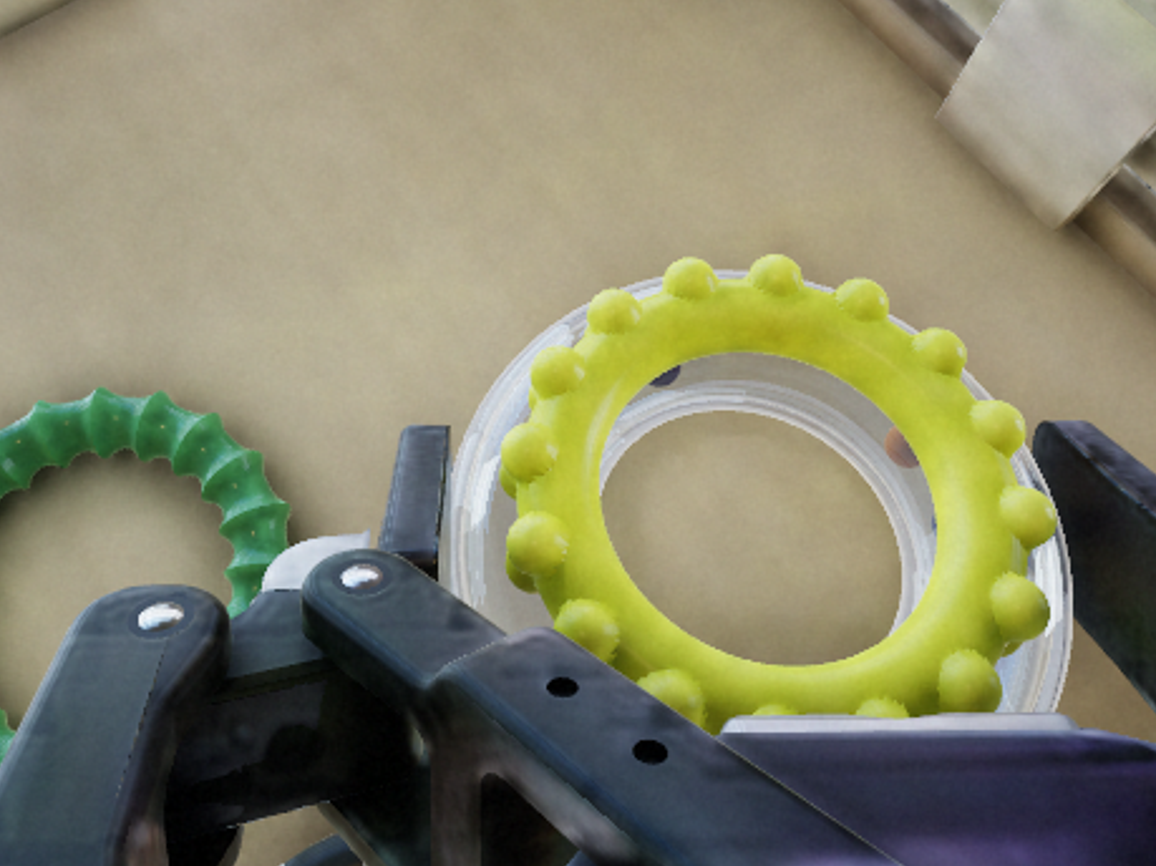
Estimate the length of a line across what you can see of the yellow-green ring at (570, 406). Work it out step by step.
Real span ~ 6.1 cm
Opposite edges: (519, 513), (1012, 469)
Span in pixels = sqrt((1012 - 519)**2 + (513 - 469)**2) = 495 px
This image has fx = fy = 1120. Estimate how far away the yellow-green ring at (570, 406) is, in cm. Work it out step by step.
Distance from the camera = focal length * real span / span in pixels = 1120 * 6.1 / 495 = 13.8 cm
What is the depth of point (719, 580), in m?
0.177
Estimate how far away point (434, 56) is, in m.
0.221
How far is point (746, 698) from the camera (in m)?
0.122
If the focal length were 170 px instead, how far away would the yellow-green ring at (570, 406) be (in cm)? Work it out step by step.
Distance from the camera = focal length * real span / span in pixels = 170 * 6.1 / 495 = 2.1 cm
